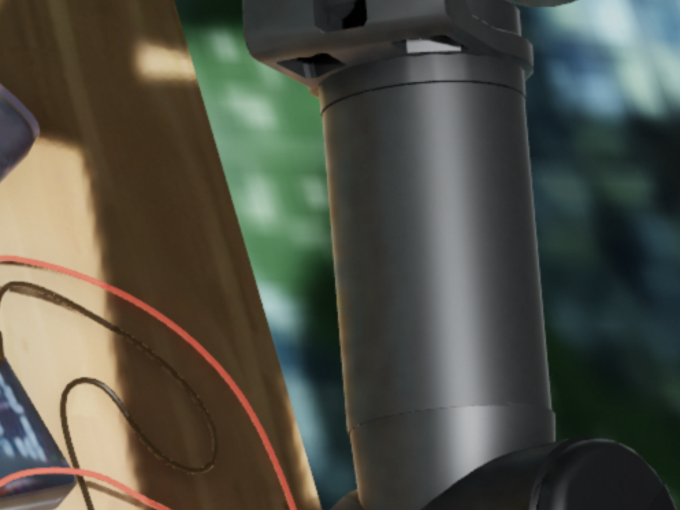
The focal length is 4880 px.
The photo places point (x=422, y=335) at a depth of 1.75 metres.
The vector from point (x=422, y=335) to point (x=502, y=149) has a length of 0.08 metres.
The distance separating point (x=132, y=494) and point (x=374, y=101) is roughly 0.31 metres.
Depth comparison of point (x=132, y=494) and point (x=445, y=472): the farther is point (x=132, y=494).
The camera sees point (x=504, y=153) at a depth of 1.78 metres.
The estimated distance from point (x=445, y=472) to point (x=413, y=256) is 0.08 metres.
